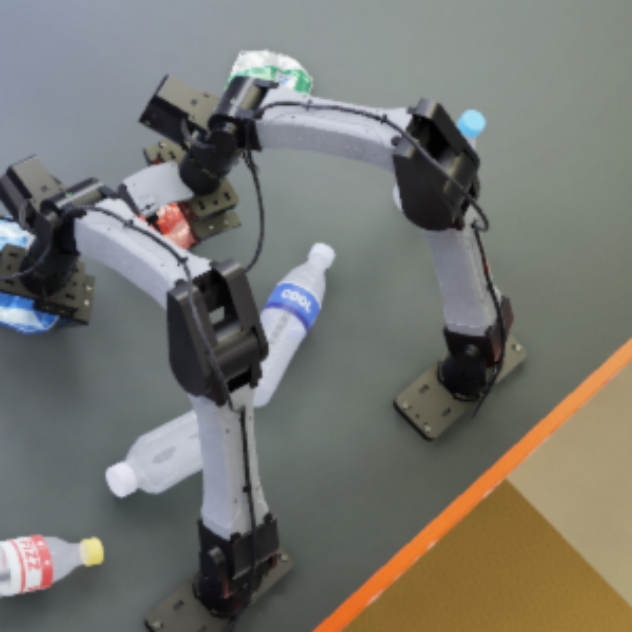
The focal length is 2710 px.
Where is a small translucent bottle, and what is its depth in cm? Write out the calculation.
Position in the image: (180, 442)
Endpoints: (144, 435), (172, 485)
Apparent size = √((172 - 144)² + (485 - 435)²) = 57 px
Actual size ≈ 7.0 cm
Depth = focal length · actual size / apparent size = 2710 · 7.0 / 57 = 332.8 cm
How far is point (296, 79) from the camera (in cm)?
355.0
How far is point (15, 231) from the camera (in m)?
3.33
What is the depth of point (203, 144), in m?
3.20
